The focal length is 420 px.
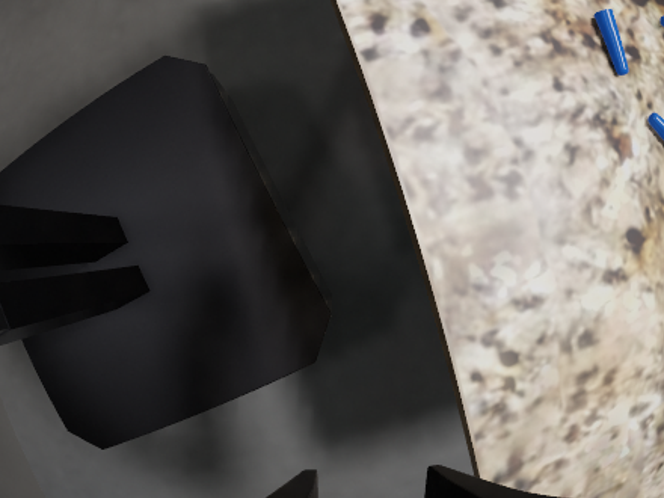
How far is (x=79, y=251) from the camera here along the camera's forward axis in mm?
555

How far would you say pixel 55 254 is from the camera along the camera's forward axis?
0.501m

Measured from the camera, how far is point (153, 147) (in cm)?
66.8

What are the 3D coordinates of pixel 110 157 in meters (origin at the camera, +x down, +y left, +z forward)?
(-0.158, 0.399, 0.669)

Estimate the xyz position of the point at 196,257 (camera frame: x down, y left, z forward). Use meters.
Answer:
(0.016, 0.224, 0.672)

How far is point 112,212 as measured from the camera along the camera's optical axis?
0.672 meters

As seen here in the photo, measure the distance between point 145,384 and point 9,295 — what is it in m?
0.389

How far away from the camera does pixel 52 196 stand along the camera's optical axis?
67.3 centimetres

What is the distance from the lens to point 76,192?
0.672 metres

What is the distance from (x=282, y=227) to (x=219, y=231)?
0.348ft

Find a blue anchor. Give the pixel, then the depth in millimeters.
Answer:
(620, 65), 129 millimeters

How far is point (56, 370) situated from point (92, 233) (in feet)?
1.121

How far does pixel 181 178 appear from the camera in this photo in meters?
0.669

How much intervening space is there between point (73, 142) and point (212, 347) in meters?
0.463

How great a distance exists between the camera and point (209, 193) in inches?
26.33
